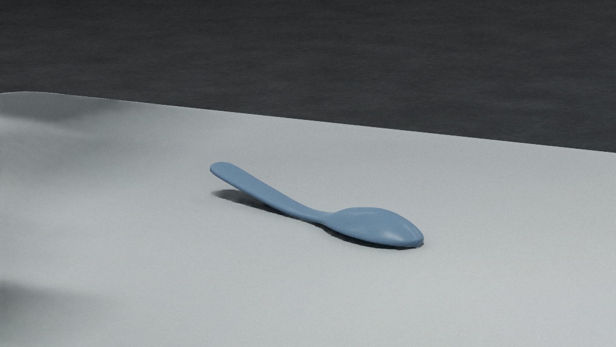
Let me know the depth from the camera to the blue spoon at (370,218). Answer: 114.6 cm
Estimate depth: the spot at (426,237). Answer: 115.6 cm
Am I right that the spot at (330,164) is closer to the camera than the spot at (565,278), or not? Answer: no
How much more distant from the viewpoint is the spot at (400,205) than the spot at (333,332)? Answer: 21.1 cm
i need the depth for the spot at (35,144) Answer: 136.4 cm
